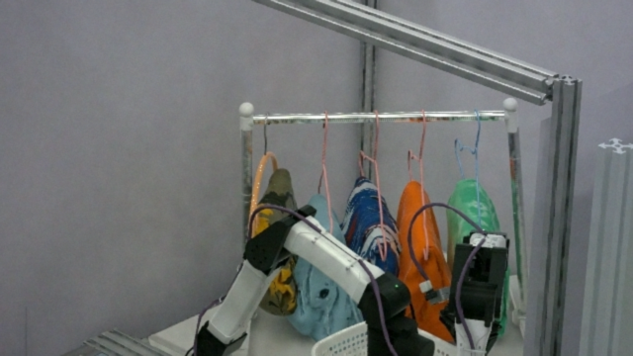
How far into the scene is the white plastic basket at (x=351, y=329), counting from the camera? Give it in feet. Round it. Tell me briefly. The depth is 15 ft.
Guess how far the clothes rack at (x=516, y=285) is from the lens. Give it in feet. Round it. Tell me briefly. Maybe 16 ft.
Measure how far the spot at pixel (x=567, y=222) and the orange hanger at (x=272, y=155) are from each other. Give it in feet. Round it. Tell me briefly. About 4 ft apart.
Find the depth of the spot at pixel (x=235, y=16). Give it in feet. Round it. Tell me briefly. I'd say 15 ft.
is the spot at pixel (x=283, y=93) closer than 9 ft to the camera
(Y/N) N
The spot at pixel (x=477, y=332) is it farther from camera than the orange hanger at (x=272, y=155)? (Y/N) N
